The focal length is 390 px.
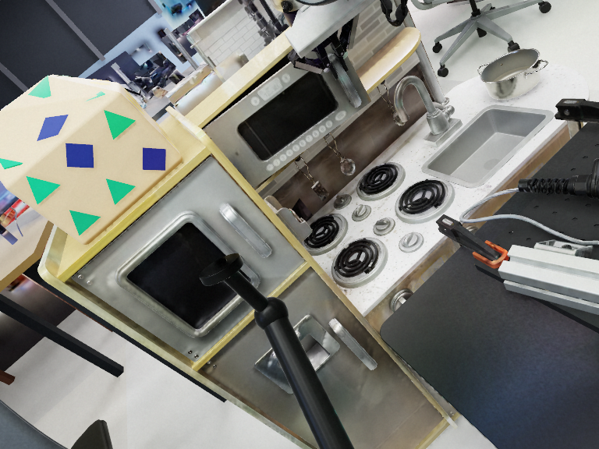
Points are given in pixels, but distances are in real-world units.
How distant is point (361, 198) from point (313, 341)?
39.7 cm

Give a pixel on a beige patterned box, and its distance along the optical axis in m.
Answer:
(62, 156), 0.472 m

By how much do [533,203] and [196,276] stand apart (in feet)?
1.603

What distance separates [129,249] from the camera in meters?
0.533

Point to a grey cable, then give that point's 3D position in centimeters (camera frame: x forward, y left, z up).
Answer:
(462, 215), at (55.0, -23.1, 1.3)

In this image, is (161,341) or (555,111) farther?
(555,111)

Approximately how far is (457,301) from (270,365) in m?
0.367

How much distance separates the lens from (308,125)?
79.0 cm

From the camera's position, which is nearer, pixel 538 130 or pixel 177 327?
pixel 177 327

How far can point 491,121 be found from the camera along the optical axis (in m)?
0.985

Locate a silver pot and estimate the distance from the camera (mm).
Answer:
(518, 64), 989 mm

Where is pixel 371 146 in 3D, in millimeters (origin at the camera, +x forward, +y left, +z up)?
(1091, -202, 220)

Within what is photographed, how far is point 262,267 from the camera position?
631 millimetres

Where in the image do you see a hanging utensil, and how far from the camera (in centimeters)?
(346,167), 101.5 centimeters

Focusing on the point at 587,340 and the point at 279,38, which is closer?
the point at 587,340

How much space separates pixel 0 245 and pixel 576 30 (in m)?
2.784

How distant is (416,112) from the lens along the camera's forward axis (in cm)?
111.3

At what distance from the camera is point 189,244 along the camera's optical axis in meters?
0.566

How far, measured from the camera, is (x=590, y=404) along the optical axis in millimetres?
358

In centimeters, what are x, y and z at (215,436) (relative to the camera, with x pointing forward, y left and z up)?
(149.4, 32.2, -81.3)

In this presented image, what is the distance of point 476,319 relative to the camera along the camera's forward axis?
474 millimetres
